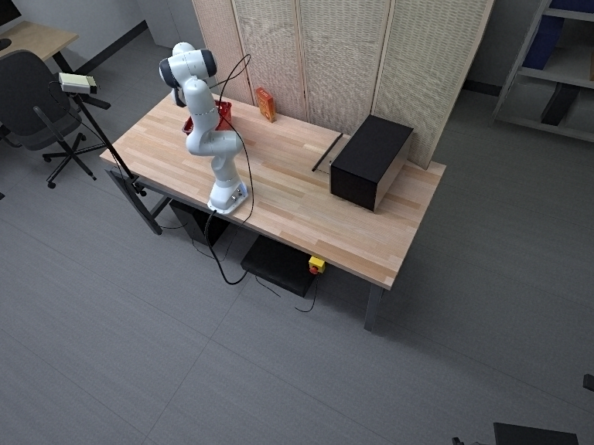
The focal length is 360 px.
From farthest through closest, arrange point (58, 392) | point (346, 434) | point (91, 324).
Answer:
point (91, 324)
point (58, 392)
point (346, 434)

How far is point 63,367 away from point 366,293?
6.407 ft

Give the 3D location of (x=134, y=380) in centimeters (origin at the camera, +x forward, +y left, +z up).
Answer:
(216.3, 97.6, -94.8)

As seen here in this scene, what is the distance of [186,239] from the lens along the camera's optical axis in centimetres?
270.8

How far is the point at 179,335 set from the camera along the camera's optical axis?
7.523 feet

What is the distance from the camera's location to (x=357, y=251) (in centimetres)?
163.2

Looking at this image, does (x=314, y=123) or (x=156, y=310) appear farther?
(x=156, y=310)

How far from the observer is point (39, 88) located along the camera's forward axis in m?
2.514

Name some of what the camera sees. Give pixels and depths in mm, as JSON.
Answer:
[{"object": "toaster oven", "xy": [370, 160], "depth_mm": 1625}]

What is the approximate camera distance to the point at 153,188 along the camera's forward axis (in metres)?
2.052

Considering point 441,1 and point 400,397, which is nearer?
point 441,1

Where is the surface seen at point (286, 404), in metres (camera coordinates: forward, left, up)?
(2.014, 0.058, -1.017)

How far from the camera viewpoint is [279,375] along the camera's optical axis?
82.85 inches

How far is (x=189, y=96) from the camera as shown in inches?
53.67

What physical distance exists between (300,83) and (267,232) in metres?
0.862

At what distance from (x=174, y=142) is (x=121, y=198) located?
1.144 meters

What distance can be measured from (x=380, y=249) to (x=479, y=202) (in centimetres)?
143.1

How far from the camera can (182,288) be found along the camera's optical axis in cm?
247.9
